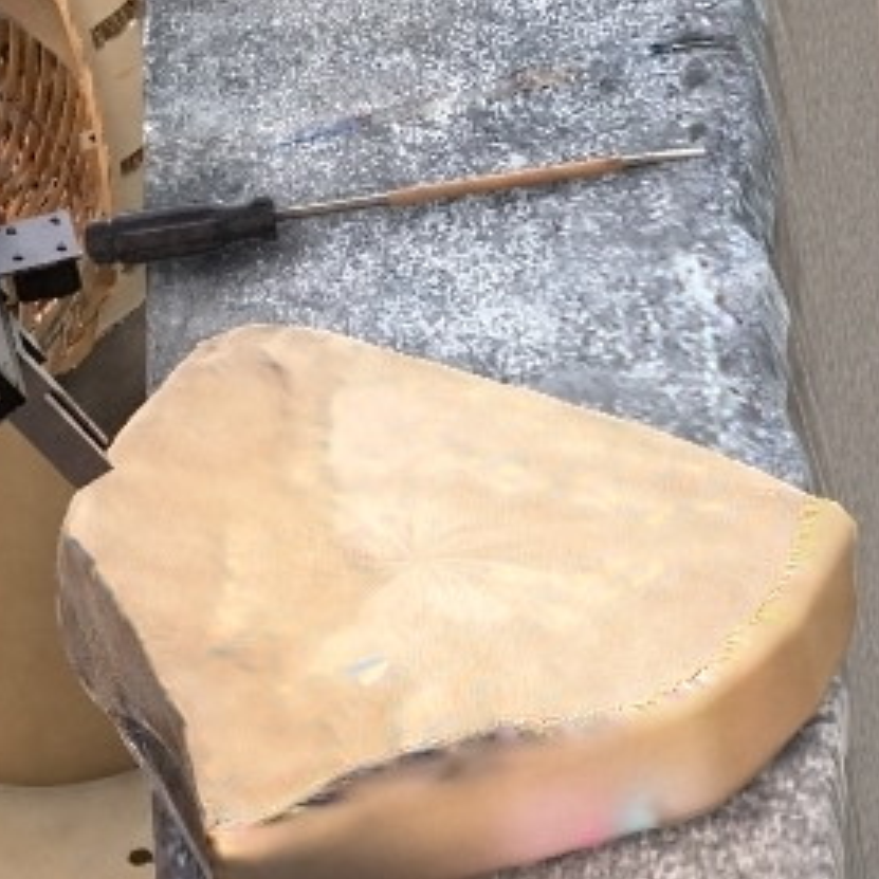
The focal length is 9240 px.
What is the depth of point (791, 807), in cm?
338.4
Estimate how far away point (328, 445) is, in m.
3.482
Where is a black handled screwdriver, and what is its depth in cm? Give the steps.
Location: (138, 230)
Edges: (86, 244), (694, 157)
Size in the image = sqrt((694 - 86)**2 + (244 - 157)**2) = 614 px
Real size ~ 24.3 cm
Depth = focal length * real size / size in the image = 9240 * 24.3 / 614 = 365.7 cm
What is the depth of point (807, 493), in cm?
352.3
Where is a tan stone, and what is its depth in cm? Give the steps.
Location: (493, 614)
Edges: (57, 562), (764, 767)
Size in the image = sqrt((764 - 57)**2 + (767 - 562)**2) = 736 px
Real size ~ 28.5 cm
Depth = focal length * real size / size in the image = 9240 * 28.5 / 736 = 357.8 cm
